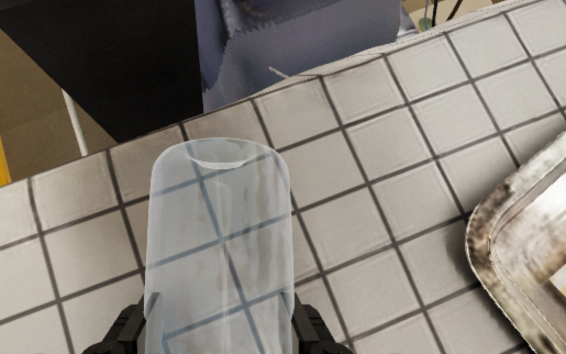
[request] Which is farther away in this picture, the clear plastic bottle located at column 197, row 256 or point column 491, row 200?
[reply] Point column 491, row 200.
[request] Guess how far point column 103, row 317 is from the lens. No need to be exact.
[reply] 0.16 metres.
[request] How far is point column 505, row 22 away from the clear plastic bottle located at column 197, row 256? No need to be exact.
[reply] 0.27 metres.
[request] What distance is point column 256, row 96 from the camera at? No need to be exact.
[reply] 0.20 metres.
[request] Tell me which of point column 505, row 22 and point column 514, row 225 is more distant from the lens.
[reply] Point column 505, row 22.
